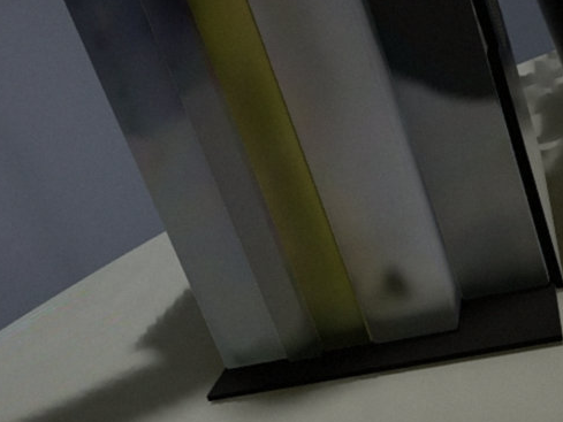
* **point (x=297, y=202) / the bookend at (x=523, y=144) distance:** 2 inches
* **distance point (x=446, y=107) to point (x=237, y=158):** 2 inches
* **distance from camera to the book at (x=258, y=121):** 6 inches
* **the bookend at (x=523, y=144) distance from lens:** 6 inches
